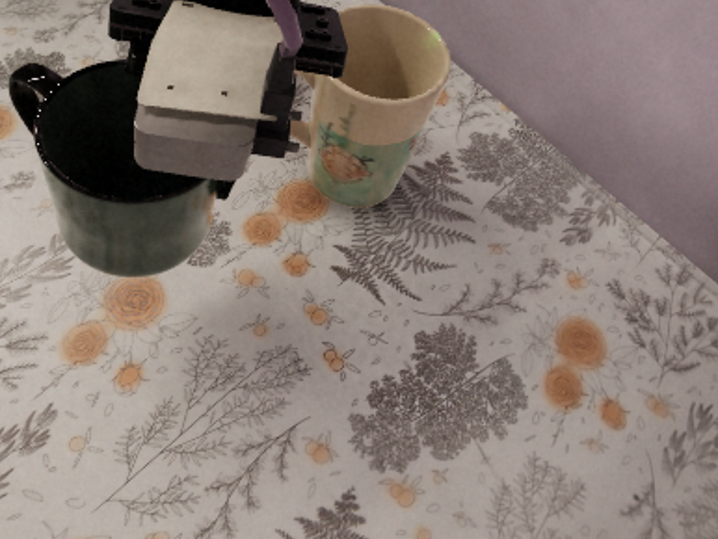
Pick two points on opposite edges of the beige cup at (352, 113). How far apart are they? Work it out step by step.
Actual span ~ 15.1 cm
Endpoints: (315, 187), (404, 11)
Span in pixels = sqrt((404 - 315)**2 + (187 - 11)**2) = 197 px
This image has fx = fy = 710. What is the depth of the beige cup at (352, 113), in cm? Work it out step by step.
Depth = focal length * actual span / span in pixels = 710 * 15.1 / 197 = 54.4 cm
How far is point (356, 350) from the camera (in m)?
0.495
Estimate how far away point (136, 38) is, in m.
0.303
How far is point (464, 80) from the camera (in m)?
0.665
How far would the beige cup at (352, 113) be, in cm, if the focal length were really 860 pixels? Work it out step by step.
Depth = focal length * actual span / span in pixels = 860 * 15.1 / 197 = 65.9 cm
